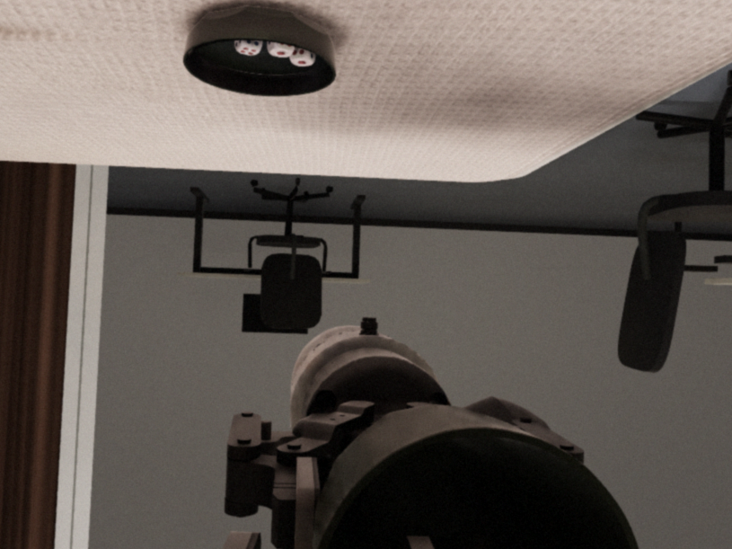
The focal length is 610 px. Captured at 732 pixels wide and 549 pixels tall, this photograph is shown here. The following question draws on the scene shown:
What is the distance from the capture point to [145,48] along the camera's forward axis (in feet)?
1.137

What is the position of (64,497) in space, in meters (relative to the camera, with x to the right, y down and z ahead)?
(-0.522, 0.385, 1.036)

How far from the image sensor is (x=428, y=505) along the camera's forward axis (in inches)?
7.86

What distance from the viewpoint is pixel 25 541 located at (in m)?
0.977

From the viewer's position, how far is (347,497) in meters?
0.134

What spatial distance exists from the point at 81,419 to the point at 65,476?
9.9cm

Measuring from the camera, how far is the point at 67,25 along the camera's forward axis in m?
0.318

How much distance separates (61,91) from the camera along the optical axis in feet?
1.398

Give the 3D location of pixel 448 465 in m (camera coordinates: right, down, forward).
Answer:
(0.027, 0.062, 0.201)

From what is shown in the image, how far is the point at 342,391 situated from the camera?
0.953ft

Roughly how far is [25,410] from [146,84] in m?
0.773

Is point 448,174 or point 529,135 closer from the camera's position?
point 529,135

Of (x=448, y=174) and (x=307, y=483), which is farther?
(x=448, y=174)

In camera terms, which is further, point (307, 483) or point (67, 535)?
point (67, 535)

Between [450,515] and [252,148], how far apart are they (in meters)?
0.456

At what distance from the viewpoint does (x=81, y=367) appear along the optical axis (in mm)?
1056

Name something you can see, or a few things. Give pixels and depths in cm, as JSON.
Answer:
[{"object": "black dish", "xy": [269, 73], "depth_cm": 36.2}]

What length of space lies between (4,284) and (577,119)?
0.872 metres
